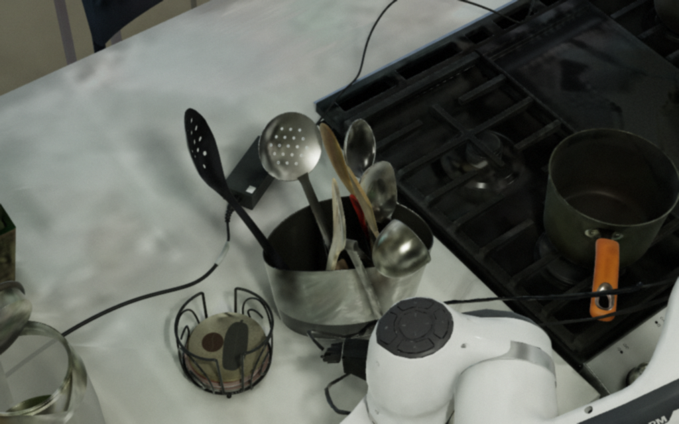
Work out how far the metal skimmer at (308,157) is from the camera's viewpoint. Give it in feet.
Around 4.7 ft.
Which one's nearer, the black stovetop grate at (418,197) or the steel ladle at (394,240)?
The steel ladle.
Which is farther from the spot the photo was taken from, the black spoon at (212,179) or the spot at pixel (451,369)?
The black spoon at (212,179).
